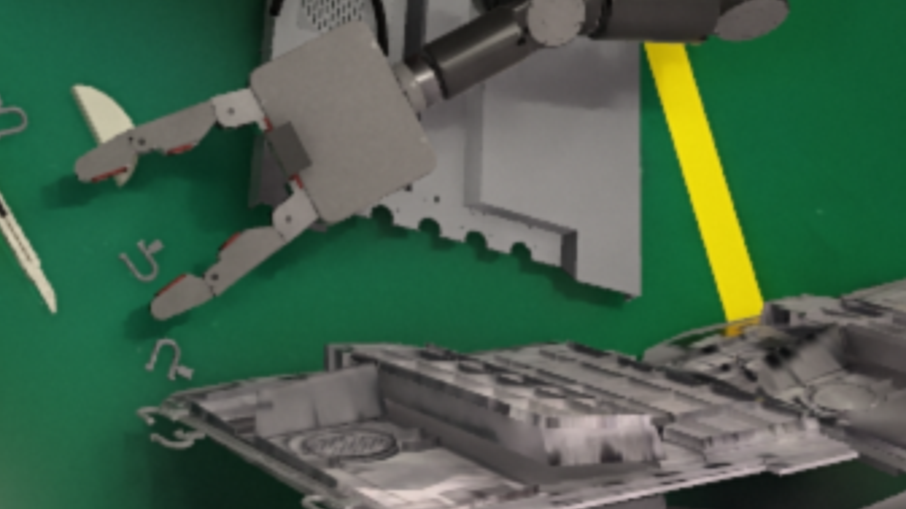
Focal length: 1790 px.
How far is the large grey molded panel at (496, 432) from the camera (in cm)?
138.9
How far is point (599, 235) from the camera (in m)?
1.73
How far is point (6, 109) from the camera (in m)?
1.50
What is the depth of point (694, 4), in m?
1.62
